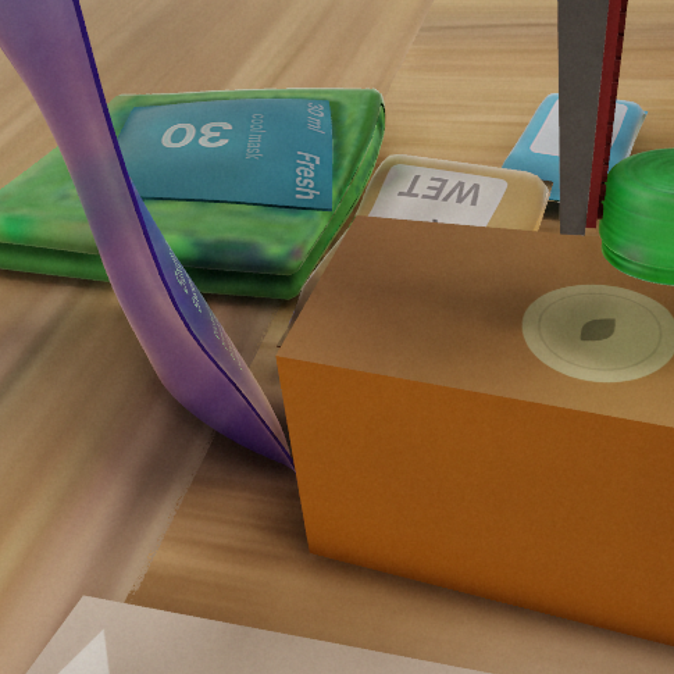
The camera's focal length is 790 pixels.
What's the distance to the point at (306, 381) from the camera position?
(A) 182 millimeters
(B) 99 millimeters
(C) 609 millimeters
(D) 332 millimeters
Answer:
(A)
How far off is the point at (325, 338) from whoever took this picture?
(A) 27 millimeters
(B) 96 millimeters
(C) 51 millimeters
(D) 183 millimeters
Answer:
(D)
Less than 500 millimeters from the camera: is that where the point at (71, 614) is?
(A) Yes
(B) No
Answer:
(A)
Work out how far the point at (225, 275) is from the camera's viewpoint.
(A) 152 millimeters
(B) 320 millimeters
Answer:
(B)
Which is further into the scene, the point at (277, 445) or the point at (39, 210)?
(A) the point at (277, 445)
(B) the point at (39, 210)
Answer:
(B)
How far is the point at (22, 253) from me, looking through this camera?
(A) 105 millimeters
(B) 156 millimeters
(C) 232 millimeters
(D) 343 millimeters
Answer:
(D)
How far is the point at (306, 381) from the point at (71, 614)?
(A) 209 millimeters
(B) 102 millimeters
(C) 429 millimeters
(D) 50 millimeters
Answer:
(B)
